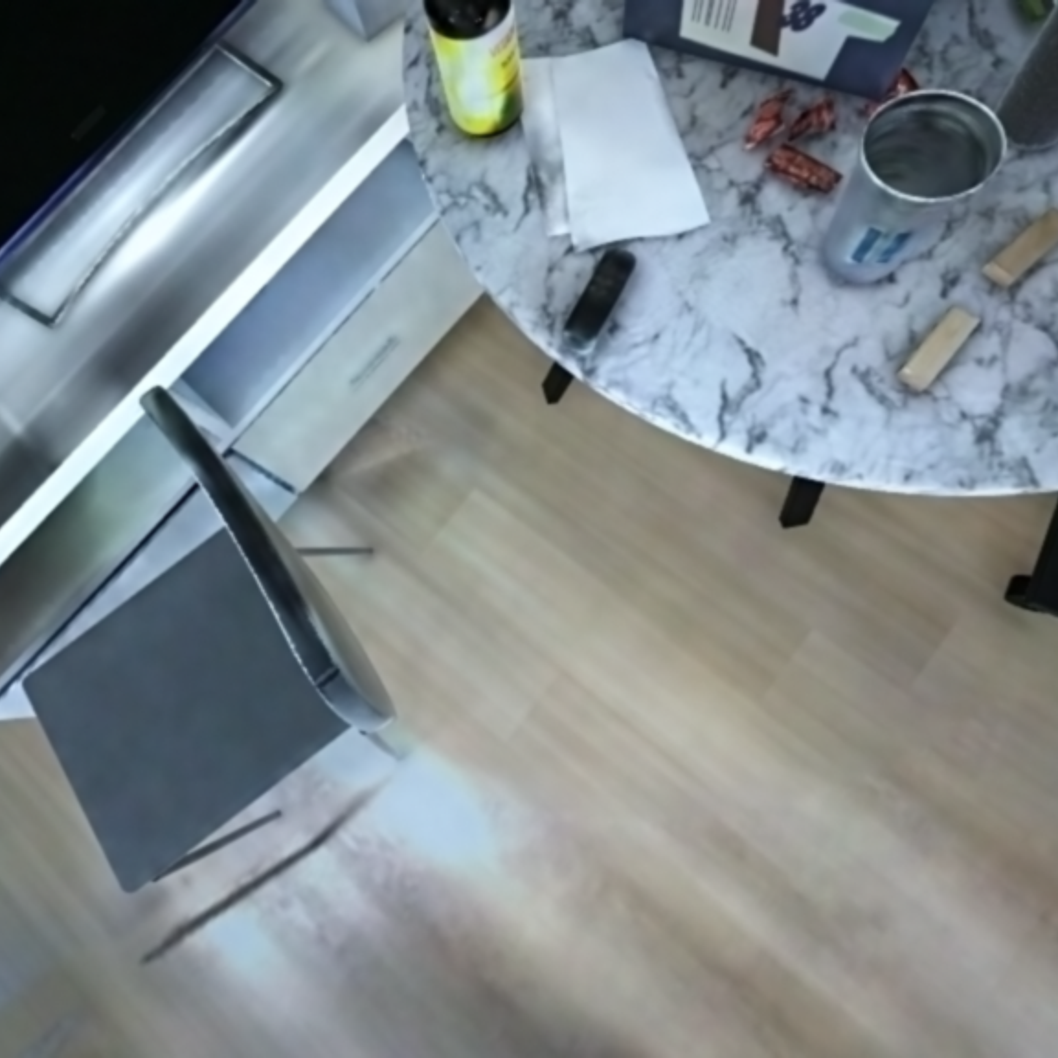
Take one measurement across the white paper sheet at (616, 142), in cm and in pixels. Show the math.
True size ~ 11.4 cm
Edges: (563, 152), (677, 131)
Size in the image = sqrt((677 - 563)**2 + (152 - 131)**2) = 116 px
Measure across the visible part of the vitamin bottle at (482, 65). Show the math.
True size ~ 7.5 cm
Edges: (441, 71), (519, 60)
Size in the image = sqrt((519 - 441)**2 + (71 - 60)**2) = 79 px
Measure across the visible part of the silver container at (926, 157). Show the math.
True size ~ 9.2 cm
Edges: (859, 136), (939, 222)
Size in the image = sqrt((939 - 859)**2 + (222 - 136)**2) = 117 px
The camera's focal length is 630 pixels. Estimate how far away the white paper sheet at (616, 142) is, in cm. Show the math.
Depth = focal length * true size / size in the image = 630 * 11.4 / 116 = 61.9 cm
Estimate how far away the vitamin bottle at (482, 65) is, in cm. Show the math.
Depth = focal length * true size / size in the image = 630 * 7.5 / 79 = 59.8 cm
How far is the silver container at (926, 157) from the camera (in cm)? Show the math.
Depth = focal length * true size / size in the image = 630 * 9.2 / 117 = 49.5 cm
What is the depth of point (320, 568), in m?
1.37
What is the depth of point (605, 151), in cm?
63.3
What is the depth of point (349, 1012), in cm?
117.8
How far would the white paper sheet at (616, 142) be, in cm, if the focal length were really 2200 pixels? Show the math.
Depth = focal length * true size / size in the image = 2200 * 11.4 / 116 = 216.2 cm
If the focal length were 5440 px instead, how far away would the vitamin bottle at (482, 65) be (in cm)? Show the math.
Depth = focal length * true size / size in the image = 5440 * 7.5 / 79 = 516.5 cm
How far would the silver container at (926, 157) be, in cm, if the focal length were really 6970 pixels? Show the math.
Depth = focal length * true size / size in the image = 6970 * 9.2 / 117 = 548.1 cm
